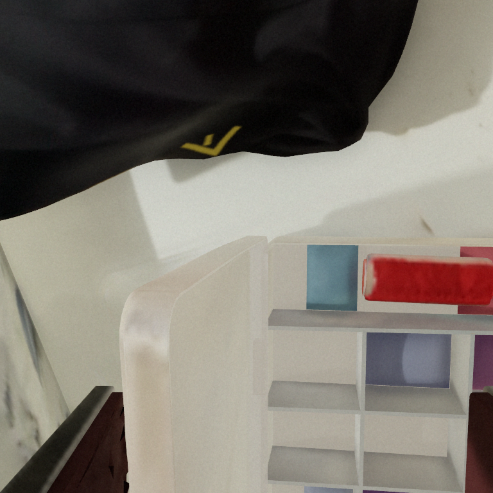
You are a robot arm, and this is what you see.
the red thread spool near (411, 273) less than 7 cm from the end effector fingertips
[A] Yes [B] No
[B] No
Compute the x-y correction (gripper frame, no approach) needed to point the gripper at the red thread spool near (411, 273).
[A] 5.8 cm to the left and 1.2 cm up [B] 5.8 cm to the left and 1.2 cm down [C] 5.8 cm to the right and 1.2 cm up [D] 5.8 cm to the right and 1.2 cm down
[C] 5.8 cm to the right and 1.2 cm up
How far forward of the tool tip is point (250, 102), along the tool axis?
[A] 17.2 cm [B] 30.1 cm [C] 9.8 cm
[C] 9.8 cm
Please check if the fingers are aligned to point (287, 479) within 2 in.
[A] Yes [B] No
[B] No
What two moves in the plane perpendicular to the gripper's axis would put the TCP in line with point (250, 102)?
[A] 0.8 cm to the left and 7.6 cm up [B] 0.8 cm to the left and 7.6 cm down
[A] 0.8 cm to the left and 7.6 cm up
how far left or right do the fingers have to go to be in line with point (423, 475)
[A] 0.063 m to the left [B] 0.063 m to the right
[B] 0.063 m to the right
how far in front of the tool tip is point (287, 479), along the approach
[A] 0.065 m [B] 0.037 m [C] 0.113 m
[C] 0.113 m
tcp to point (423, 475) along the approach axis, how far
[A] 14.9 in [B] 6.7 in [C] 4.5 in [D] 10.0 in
[C] 4.5 in
